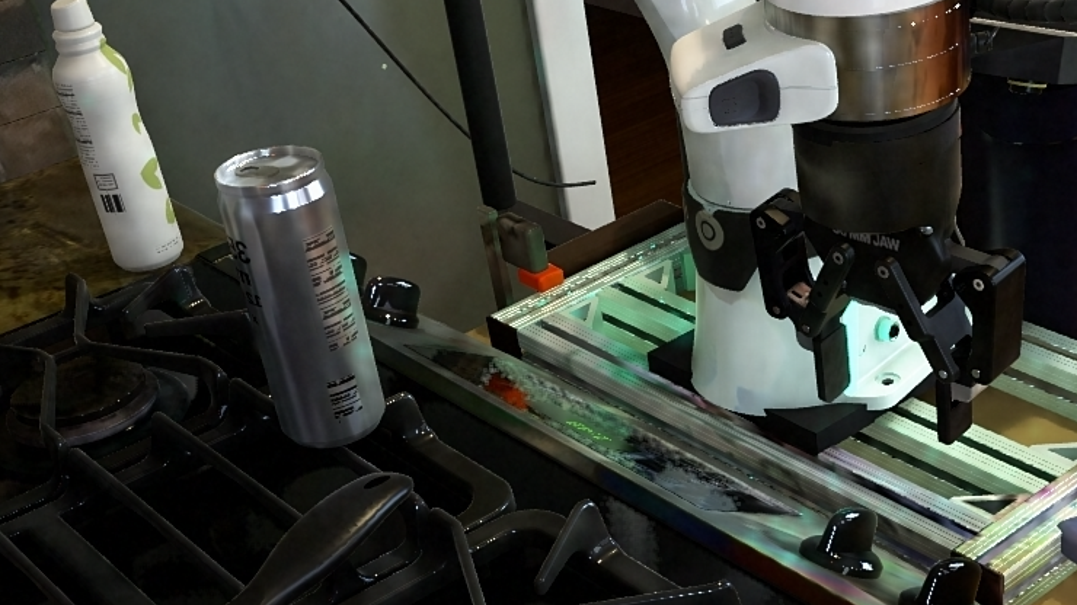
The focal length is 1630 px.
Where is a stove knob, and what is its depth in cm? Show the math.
Location: (855, 524)
Edge pixels: (800, 543), (872, 543)
Apparent size = 872 − 800 = 72 px
Physical size ≈ 4.1 cm
Depth = focal length × physical size / apparent size = 1630 × 4.1 / 72 = 92.8 cm
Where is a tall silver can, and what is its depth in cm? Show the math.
Location: (297, 229)
Edge pixels: (262, 148), (343, 444)
Apparent size = √((343 − 262)² + (444 − 148)²) = 307 px
Physical size ≈ 16.0 cm
Depth = focal length × physical size / apparent size = 1630 × 16.0 / 307 = 85.0 cm
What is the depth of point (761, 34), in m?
0.693
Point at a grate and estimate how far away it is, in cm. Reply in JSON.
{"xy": [89, 477], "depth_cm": 89.9}
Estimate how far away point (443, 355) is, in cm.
110.7
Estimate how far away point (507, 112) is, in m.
1.768
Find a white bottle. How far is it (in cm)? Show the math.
Location: (114, 153)
Edge pixels: (76, 30), (155, 268)
Apparent size = √((155 − 76)² + (268 − 30)²) = 251 px
Physical size ≈ 18.0 cm
Depth = focal length × physical size / apparent size = 1630 × 18.0 / 251 = 116.9 cm
